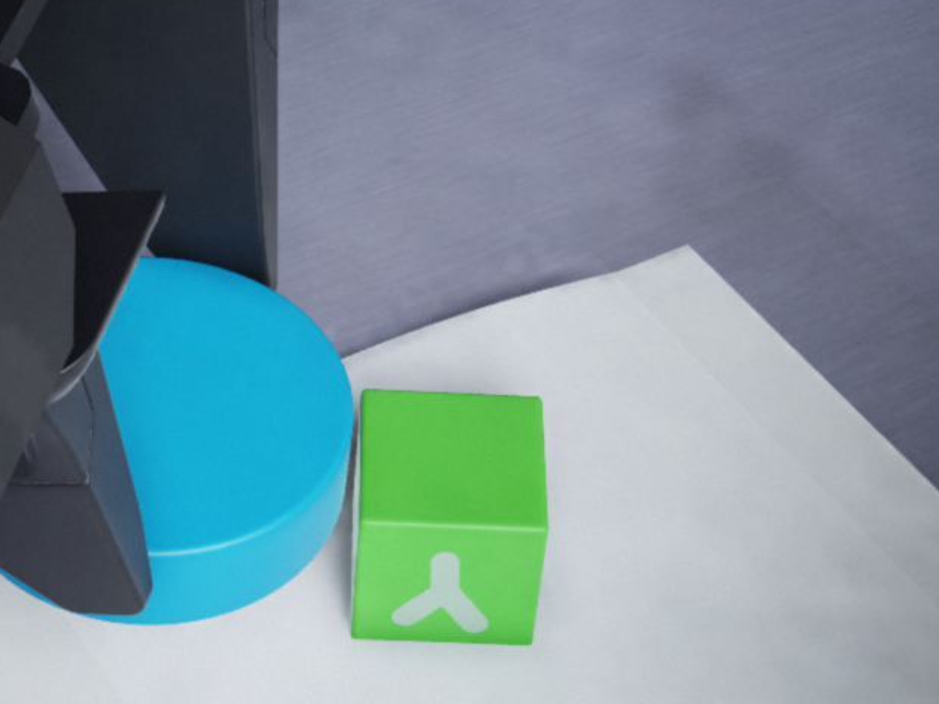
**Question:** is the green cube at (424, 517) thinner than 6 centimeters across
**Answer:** Yes

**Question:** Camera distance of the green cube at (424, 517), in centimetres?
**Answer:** 39.7

